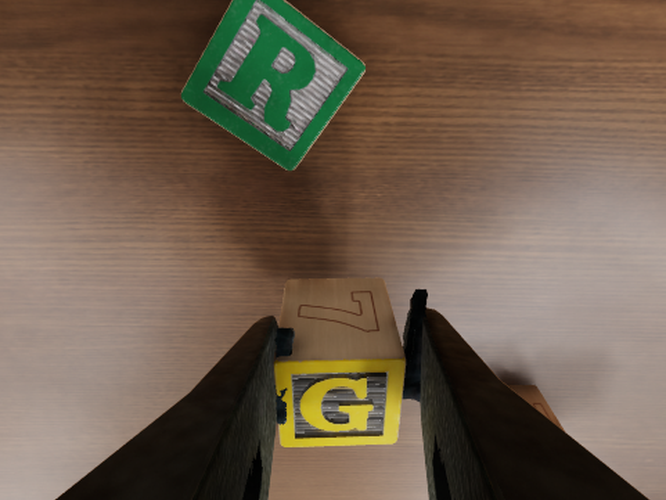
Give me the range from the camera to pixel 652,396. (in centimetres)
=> Looks like 16.6 cm.
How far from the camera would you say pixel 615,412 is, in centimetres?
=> I'd say 17.1 cm.
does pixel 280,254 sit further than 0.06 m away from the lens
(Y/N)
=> Y.
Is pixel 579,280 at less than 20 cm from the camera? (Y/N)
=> Y.
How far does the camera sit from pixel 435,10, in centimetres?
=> Close to 8.6 cm.
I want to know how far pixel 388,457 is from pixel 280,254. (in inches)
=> Straight line: 4.7 in.
